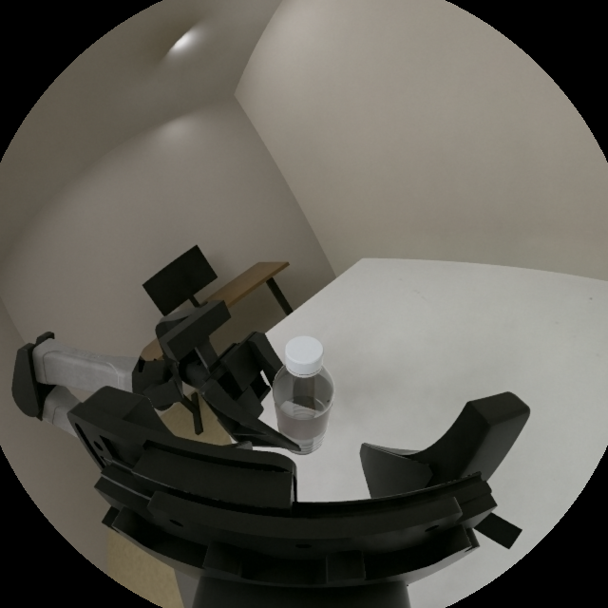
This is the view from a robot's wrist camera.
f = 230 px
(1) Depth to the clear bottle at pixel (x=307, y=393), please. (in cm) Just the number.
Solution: 17.3
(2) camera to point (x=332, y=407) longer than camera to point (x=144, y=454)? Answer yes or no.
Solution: yes
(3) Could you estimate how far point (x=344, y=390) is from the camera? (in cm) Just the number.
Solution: 43.5
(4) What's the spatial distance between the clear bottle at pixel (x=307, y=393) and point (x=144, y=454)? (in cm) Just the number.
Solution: 15.2
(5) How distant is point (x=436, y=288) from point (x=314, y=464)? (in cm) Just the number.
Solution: 51.0
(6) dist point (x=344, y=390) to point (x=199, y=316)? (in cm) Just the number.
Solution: 32.0
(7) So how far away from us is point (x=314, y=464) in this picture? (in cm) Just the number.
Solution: 32.1
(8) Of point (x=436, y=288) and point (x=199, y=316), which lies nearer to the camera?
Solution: point (x=199, y=316)
